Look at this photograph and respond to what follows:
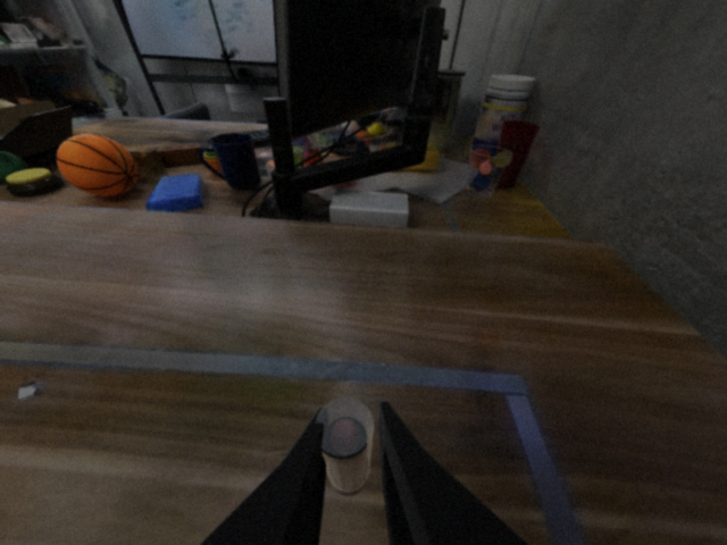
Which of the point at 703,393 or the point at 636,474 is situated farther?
the point at 703,393

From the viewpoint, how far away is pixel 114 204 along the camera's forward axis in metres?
0.55

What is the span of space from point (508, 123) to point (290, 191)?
0.57 metres

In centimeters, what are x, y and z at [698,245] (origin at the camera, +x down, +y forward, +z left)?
(-3.2, 31.6, -39.6)

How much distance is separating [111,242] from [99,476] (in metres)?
0.32

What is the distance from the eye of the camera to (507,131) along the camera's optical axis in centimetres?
61.7

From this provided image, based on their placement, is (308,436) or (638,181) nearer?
(308,436)

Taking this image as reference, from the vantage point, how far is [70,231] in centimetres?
40.0

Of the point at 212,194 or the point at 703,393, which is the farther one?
the point at 212,194

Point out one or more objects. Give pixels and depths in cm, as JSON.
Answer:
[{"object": "blue block", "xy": [175, 192], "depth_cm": 54.1}, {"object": "dark blue mug", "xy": [244, 166], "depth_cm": 57.2}, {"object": "orange toy basketball", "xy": [100, 175], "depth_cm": 51.0}, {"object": "clear cup", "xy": [479, 159], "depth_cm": 56.8}]

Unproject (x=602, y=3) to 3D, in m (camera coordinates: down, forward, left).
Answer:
(-0.504, 0.500, -0.448)

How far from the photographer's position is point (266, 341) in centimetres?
27.0

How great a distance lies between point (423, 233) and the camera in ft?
1.39

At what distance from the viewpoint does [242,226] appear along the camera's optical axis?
0.42 metres

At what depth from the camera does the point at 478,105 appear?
1.16 m

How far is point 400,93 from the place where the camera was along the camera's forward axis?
81.7 cm

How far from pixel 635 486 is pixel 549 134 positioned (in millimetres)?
692

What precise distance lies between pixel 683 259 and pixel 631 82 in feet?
1.00
